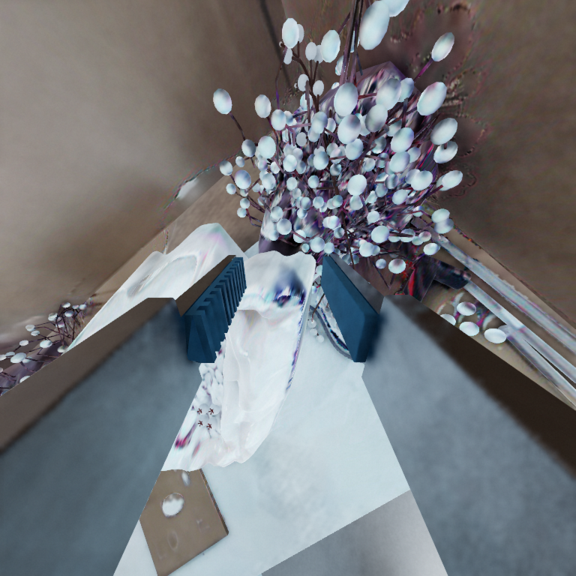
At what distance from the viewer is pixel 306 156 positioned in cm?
19.3

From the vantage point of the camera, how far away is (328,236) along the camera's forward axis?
216 mm

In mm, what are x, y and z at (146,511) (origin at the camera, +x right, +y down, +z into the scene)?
(-240, 378, 294)

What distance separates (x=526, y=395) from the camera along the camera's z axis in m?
0.018

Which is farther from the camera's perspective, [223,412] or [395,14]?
[223,412]

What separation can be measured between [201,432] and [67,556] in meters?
0.316

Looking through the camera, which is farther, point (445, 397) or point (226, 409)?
point (226, 409)

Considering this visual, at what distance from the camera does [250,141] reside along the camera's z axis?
0.153 meters

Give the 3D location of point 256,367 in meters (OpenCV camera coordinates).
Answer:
(-0.031, 0.078, 0.169)

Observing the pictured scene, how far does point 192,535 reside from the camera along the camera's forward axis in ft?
0.884

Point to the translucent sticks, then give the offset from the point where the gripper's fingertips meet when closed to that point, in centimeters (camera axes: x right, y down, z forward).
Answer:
(520, 331), offset (28.1, 6.0, 12.1)

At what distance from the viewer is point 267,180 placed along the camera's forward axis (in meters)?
0.164

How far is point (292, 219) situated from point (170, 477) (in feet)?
1.499

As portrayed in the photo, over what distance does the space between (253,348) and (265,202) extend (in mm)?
176

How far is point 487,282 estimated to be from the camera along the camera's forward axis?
0.747 feet

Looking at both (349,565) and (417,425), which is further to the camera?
(349,565)

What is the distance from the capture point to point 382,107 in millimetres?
97

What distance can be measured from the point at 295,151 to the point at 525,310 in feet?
1.070
